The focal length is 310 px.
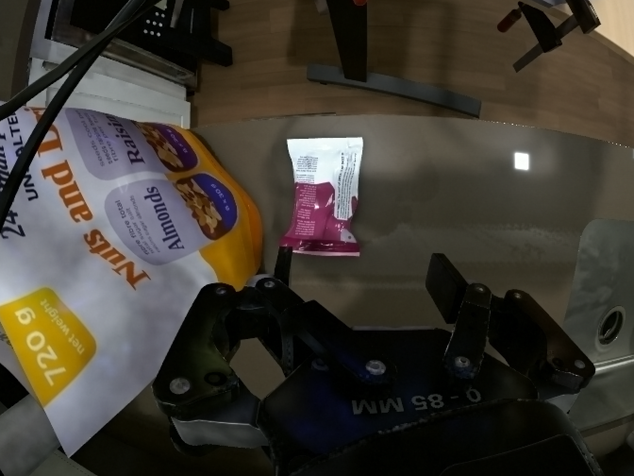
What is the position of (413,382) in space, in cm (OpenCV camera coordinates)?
(2.7, 4.0, 7.6)

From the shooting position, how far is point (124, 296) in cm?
13.5

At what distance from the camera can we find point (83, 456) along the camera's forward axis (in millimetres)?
431

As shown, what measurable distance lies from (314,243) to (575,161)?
31.5cm

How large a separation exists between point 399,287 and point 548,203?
0.198 m

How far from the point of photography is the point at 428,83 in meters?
1.069

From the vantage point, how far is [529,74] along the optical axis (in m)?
0.977

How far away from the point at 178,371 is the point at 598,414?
747 mm

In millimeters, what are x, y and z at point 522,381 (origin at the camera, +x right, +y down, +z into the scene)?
(63, 43, 73)

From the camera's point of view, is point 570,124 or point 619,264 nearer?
point 619,264

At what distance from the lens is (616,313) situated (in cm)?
47.4

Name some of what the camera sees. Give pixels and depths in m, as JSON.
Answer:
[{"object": "black step stool", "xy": [163, 23], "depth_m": 0.806}]

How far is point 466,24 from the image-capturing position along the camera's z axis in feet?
3.213

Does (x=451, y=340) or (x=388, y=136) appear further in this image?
(x=388, y=136)

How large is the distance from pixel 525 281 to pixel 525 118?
43.88 inches

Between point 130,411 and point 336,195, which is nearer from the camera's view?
point 336,195

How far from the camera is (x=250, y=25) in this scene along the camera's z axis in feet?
3.660

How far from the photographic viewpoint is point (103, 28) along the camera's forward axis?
0.601 m
